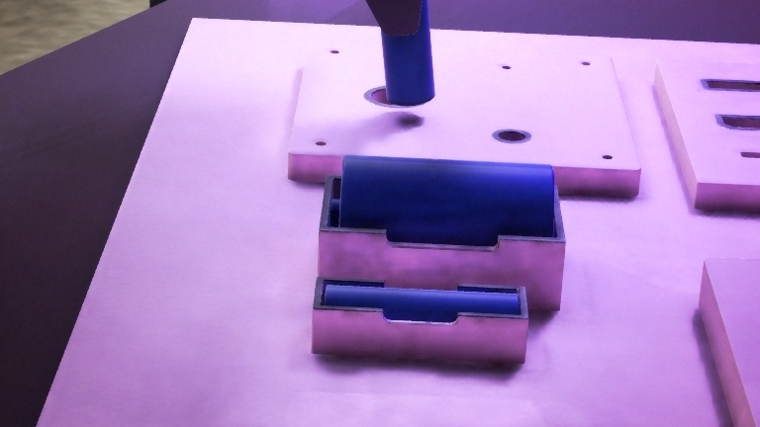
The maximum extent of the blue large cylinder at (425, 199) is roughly 5.8 centimeters.
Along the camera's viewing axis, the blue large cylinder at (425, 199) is 50.7 centimeters out.
